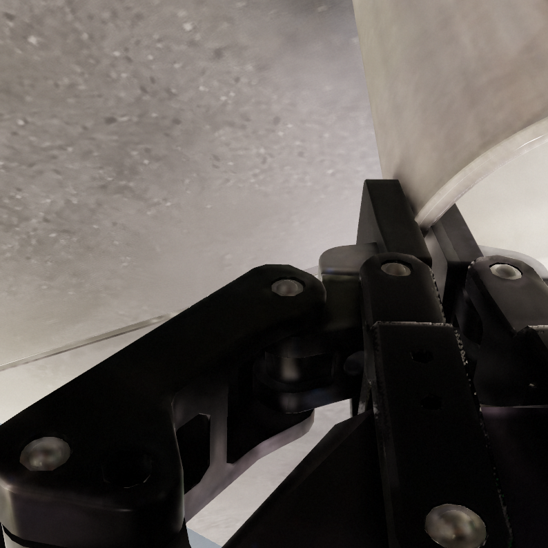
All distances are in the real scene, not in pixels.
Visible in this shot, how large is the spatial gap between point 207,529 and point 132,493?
77.2cm

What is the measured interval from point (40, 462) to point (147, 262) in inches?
13.48

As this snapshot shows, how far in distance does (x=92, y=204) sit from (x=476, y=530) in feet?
1.08

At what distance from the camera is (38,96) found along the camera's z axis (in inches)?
12.68

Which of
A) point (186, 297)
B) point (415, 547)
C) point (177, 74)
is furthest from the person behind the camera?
point (186, 297)

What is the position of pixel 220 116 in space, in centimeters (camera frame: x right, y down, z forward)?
(-2.4, -7.0, 34.1)

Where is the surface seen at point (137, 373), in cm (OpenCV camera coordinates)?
(-1.8, 1.3, 10.1)

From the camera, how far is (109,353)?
0.50 meters

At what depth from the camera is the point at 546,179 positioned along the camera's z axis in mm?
216

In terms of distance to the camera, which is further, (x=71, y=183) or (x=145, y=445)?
(x=71, y=183)

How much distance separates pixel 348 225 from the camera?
1.352 ft

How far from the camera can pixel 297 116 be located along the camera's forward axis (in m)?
0.34

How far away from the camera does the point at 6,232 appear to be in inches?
15.51

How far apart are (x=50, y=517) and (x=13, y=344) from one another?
1.388 ft

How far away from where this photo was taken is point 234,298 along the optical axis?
0.12 meters

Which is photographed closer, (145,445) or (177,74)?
(145,445)

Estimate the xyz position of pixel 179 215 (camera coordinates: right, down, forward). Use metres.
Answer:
(-0.048, -0.030, 0.394)

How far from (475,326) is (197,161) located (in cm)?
25.2

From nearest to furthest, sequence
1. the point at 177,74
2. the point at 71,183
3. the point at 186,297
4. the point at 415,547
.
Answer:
the point at 415,547
the point at 177,74
the point at 71,183
the point at 186,297

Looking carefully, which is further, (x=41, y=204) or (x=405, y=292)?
(x=41, y=204)

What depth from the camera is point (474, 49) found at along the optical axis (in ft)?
0.50

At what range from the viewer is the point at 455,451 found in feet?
0.28

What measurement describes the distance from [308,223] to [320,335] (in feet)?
0.95
